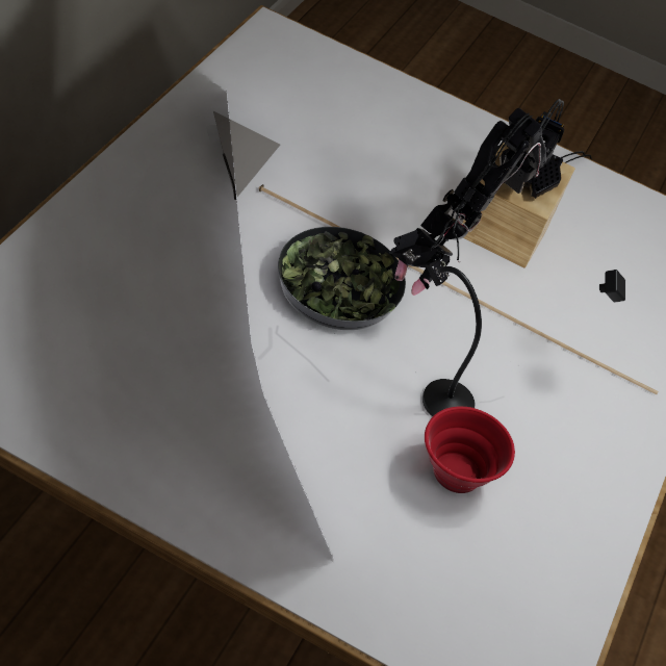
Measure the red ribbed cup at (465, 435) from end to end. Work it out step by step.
Physical span ≈ 12.7 cm
Endpoints: (456, 407), (483, 485)
Span in the image = √((483 - 456)² + (485 - 407)²) = 83 px
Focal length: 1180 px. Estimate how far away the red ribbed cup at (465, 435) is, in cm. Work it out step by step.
Distance from the camera = focal length × physical span / span in the image = 1180 × 12.7 / 83 = 180.6 cm
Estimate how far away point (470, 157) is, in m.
2.28
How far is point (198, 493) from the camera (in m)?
1.66
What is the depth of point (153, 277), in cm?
191.3
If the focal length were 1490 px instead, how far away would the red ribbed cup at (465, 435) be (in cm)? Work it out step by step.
Distance from the camera = focal length × physical span / span in the image = 1490 × 12.7 / 83 = 228.0 cm
